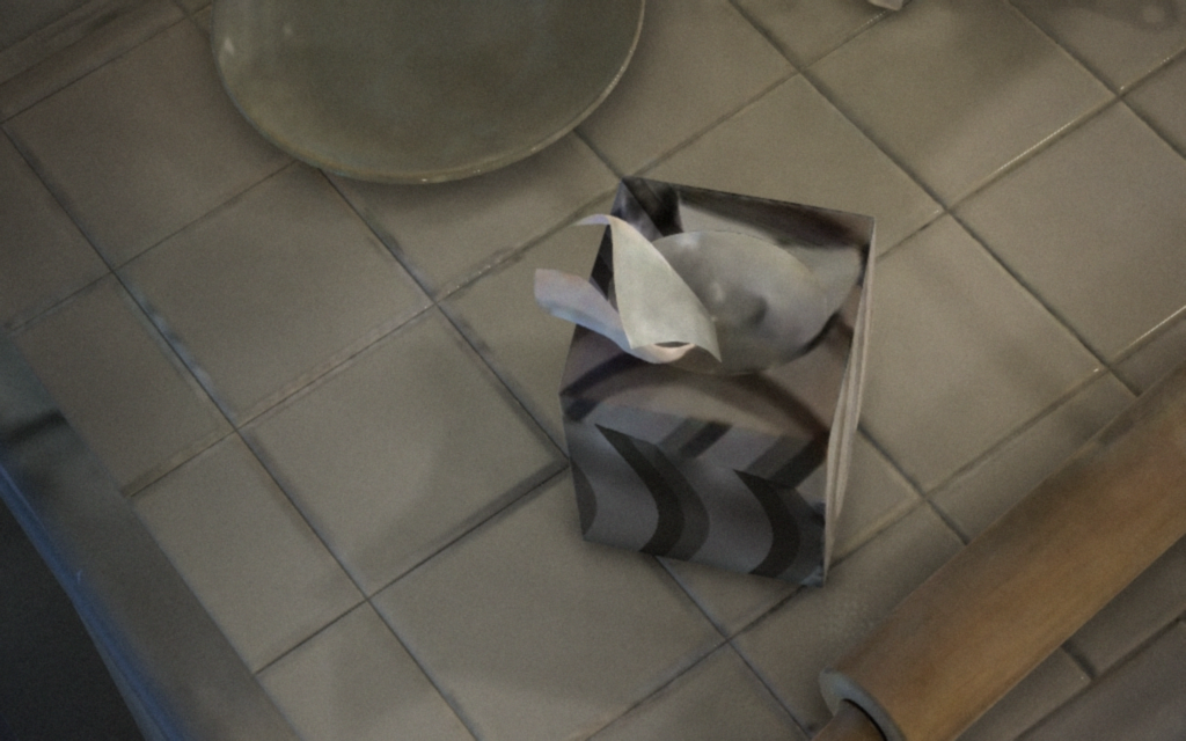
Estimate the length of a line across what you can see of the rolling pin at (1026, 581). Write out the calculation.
Real span ≈ 5.6 cm
Endpoints: (983, 531), (1072, 634)
Apparent span = sqrt((1072 - 983)^2 + (634 - 531)^2) = 136 px
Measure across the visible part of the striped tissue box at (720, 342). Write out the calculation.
Real span ≈ 16.6 cm
Endpoints: (678, 560), (749, 195)
Apparent span = sqrt((749 - 678)^2 + (560 - 195)^2) = 372 px
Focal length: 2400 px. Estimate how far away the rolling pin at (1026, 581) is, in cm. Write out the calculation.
Distance = focal length * real span / apparent span = 2400 * 5.6 / 136 = 98.8 cm
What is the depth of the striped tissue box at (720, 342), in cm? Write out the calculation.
Distance = focal length * real span / apparent span = 2400 * 16.6 / 372 = 107.1 cm
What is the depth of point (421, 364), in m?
1.118
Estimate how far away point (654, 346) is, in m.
0.916
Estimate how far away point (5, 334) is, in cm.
113.9
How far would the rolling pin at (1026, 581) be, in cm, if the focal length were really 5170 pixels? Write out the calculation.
Distance = focal length * real span / apparent span = 5170 * 5.6 / 136 = 212.9 cm
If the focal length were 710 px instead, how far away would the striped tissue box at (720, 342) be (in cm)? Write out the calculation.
Distance = focal length * real span / apparent span = 710 * 16.6 / 372 = 31.7 cm
